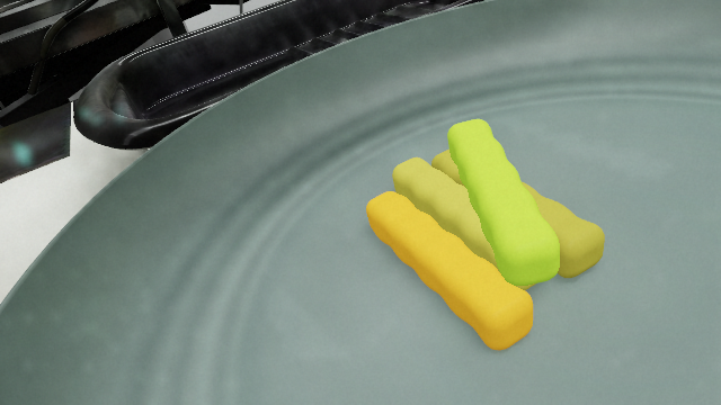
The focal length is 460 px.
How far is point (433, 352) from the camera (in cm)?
9.6
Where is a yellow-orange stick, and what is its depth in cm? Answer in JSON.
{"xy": [465, 275], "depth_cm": 9.5}
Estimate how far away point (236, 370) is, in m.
0.103
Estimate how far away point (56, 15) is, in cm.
44.8
